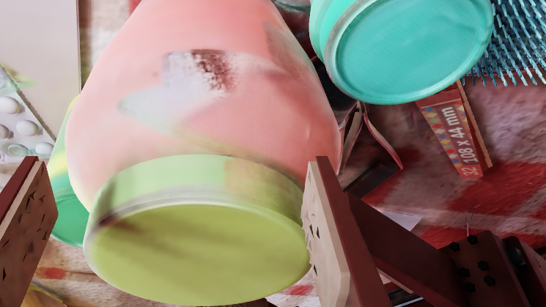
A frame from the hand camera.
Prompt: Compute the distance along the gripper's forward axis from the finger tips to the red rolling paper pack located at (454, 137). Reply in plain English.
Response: The remaining forward travel before the fingers are even with the red rolling paper pack located at (454, 137) is 14.5 cm.

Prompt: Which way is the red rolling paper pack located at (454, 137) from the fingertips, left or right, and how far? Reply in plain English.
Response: Measured sideways from the fingers, the position of the red rolling paper pack located at (454, 137) is 17.6 cm right.

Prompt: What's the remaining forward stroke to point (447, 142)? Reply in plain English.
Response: The approach depth from the fingertips to point (447, 142) is about 14.8 cm.

